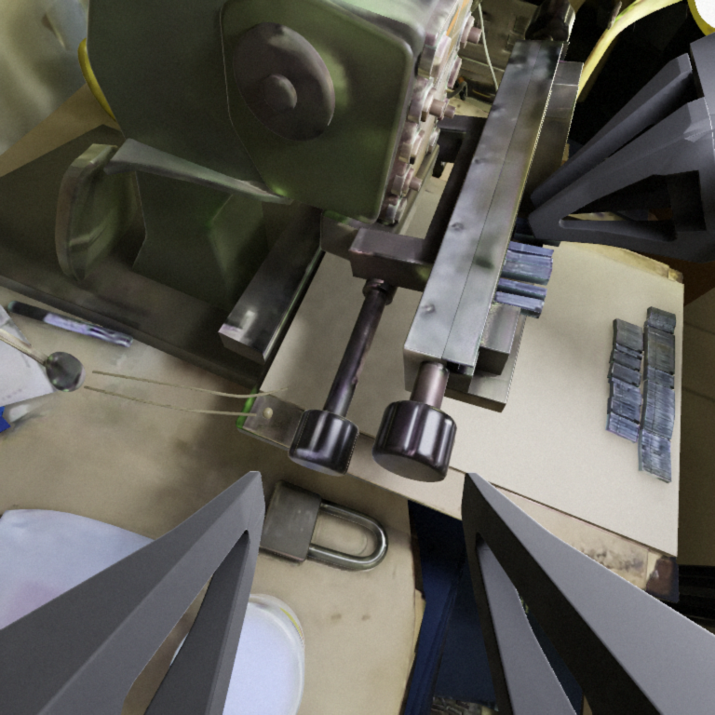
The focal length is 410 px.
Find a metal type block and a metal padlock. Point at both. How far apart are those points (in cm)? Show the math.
Metal type block: at (624, 330), depth ≈ 36.5 cm
Metal padlock: at (296, 525), depth ≈ 37.2 cm
Offset in the image plane ≈ 33.9 cm
Depth offset = 37.2 - 36.5 = 0.7 cm
Distance = sqrt(offset in the image plane^2 + depth offset^2) = sqrt(33.9^2 + 0.7^2) = 33.9 cm
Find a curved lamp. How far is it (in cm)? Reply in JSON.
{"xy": [609, 34], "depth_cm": 47.3}
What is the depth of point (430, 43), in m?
0.154
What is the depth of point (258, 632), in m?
0.271
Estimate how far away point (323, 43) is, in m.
0.165
